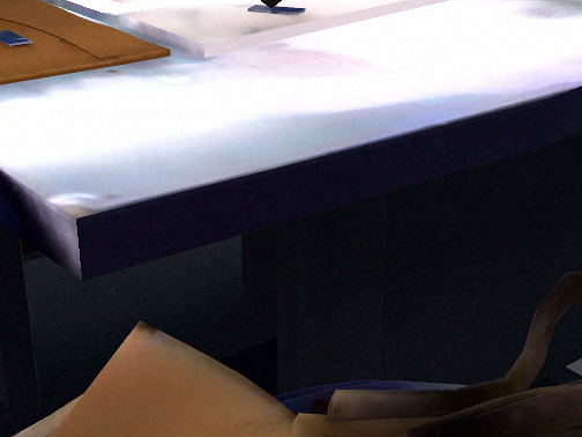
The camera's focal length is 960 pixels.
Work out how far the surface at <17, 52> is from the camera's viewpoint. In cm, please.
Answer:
88.6 centimeters.
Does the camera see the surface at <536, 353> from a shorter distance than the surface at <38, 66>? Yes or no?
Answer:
Yes.
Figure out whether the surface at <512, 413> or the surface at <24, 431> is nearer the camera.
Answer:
The surface at <512, 413>.
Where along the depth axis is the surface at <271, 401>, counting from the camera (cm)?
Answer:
46.5 centimeters.
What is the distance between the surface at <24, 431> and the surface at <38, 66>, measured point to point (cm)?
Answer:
43.1 centimeters.
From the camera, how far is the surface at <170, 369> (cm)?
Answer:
50.1 centimeters.
